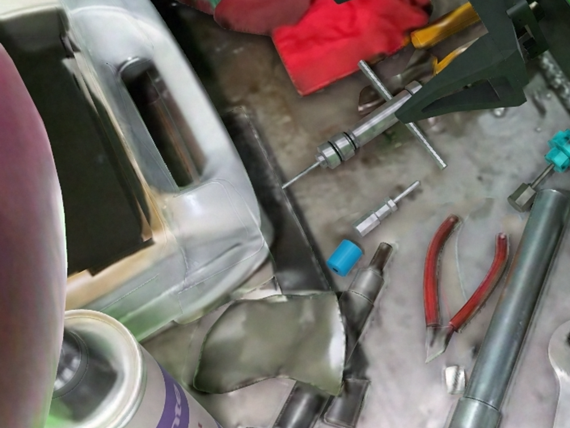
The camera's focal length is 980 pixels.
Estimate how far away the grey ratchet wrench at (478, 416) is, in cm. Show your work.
True span ~ 2.8 cm
Edge pixels: (455, 408), (497, 423)
Span in the image = sqrt((497 - 455)**2 + (423 - 408)**2) = 45 px
Depth = focal length * true span / span in the image = 980 * 2.8 / 45 = 61.0 cm
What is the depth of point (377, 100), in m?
0.73
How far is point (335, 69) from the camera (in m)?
0.74
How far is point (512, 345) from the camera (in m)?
0.63
